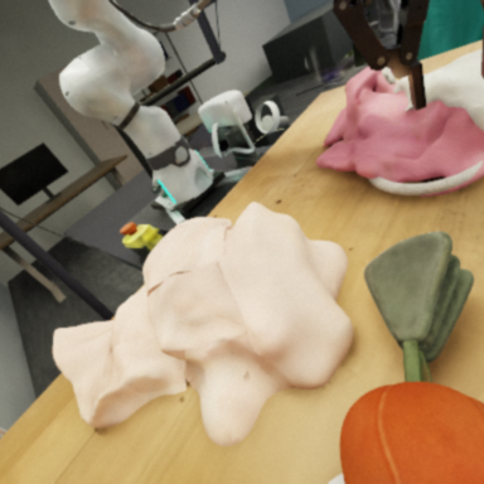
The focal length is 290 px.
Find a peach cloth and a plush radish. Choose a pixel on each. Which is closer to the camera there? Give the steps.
Peach cloth: pixel (212, 324), depth ≈ 24.8 cm
Plush radish: pixel (409, 441), depth ≈ 11.9 cm
Comparison: 11.9 < 24.8
Closer: plush radish
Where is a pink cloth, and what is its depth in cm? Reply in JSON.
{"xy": [446, 136], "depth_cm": 33.1}
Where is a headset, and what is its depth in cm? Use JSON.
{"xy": [216, 115], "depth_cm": 78.3}
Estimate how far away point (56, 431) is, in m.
0.32
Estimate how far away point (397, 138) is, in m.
0.39
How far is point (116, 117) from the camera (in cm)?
66.4
